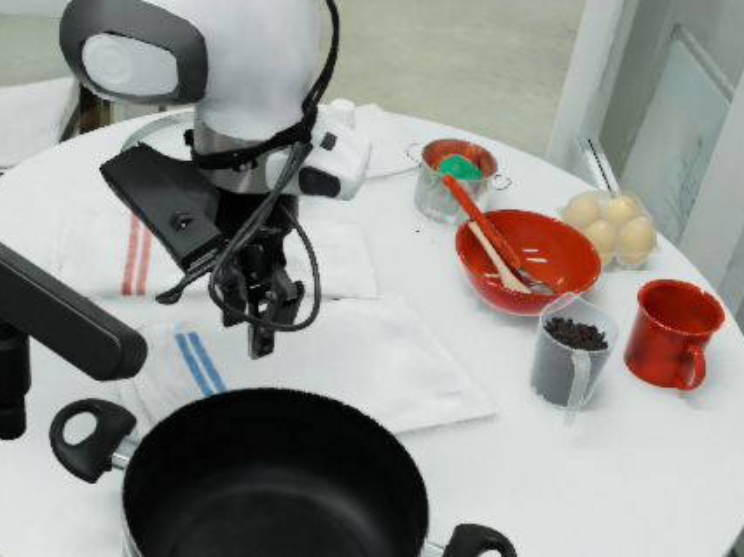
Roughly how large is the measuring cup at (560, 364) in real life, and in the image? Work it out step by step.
Real size: about 10.9 cm
Edges: (543, 401), (590, 303)
Apparent size = sqrt((590 - 543)^2 + (401 - 303)^2) = 109 px
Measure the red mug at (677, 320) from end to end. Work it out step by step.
Real size: about 11.4 cm
Edges: (661, 387), (687, 283)
Apparent size = sqrt((687 - 661)^2 + (387 - 283)^2) = 107 px
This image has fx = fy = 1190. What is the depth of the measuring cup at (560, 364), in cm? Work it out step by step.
Depth = focal length * real size / apparent size = 1190 * 10.9 / 109 = 119.0 cm
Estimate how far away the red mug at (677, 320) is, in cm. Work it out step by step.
Depth = focal length * real size / apparent size = 1190 * 11.4 / 107 = 126.8 cm
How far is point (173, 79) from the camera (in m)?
0.808
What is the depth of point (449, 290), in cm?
133.2
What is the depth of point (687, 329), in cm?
127.6
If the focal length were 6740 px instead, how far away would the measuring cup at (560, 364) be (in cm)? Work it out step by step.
Depth = focal length * real size / apparent size = 6740 * 10.9 / 109 = 674.0 cm
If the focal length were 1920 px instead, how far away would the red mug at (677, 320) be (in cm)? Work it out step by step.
Depth = focal length * real size / apparent size = 1920 * 11.4 / 107 = 204.6 cm
